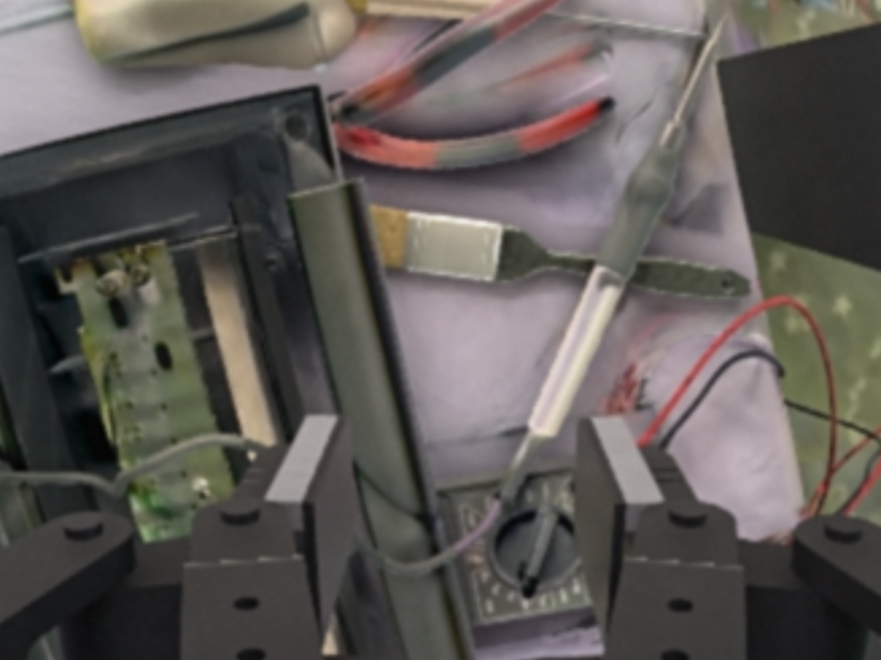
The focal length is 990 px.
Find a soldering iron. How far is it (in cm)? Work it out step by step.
Pixel: (653, 184)
Edges: (498, 501), (721, 36)
Size in the image = √((721 - 498)² + (501 - 36)²) = 516 px
Real size ≈ 20.4 cm
Depth = focal length · real size / size in the image = 990 · 20.4 / 516 = 39.1 cm
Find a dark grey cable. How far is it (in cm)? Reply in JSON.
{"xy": [219, 440], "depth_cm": 30.8}
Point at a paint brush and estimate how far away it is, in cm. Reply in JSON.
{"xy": [510, 259], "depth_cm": 38.9}
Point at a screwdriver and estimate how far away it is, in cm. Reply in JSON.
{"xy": [370, 1], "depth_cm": 36.4}
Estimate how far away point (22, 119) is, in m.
0.38
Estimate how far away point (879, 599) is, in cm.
9.6
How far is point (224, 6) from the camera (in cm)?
35.6
